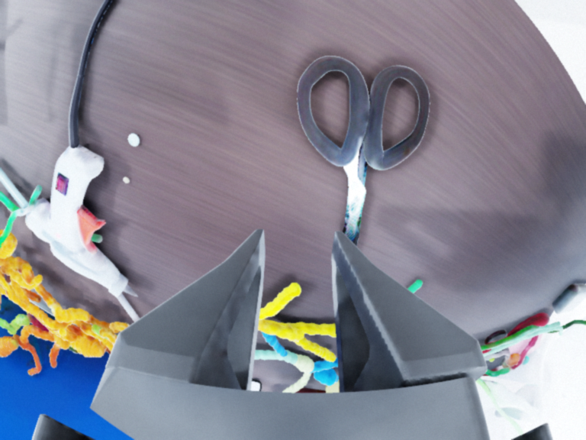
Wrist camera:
In terms of depth, which comes first from the camera: the white hot glue gun near x=61, y=221 or the black glue gun cord near x=93, y=27?
Answer: the black glue gun cord
checking depth order, the scissors near x=361, y=114 or the green pipe cleaners near x=19, y=213 nearer the camera?
Answer: the scissors
What's the straight distance from the white hot glue gun near x=61, y=221 over to the scissors near x=361, y=114? Measure in inches. Roughly is fine.
Answer: 8 inches
Which is further off, the point at x=475, y=266 or the point at x=561, y=373?
Answer: the point at x=561, y=373
Is it the point at x=536, y=368 or the translucent rod near x=12, y=187 that's farther from the camera?
Answer: the point at x=536, y=368
Measure the straight-line distance from the green pipe cleaners near x=19, y=213 to the translucent rod near x=12, y=187. Measure in inches. Roughly is fine.
Answer: 1 inch
quick check: the point at x=267, y=229 or the point at x=278, y=102 closer to cam?
Answer: the point at x=278, y=102
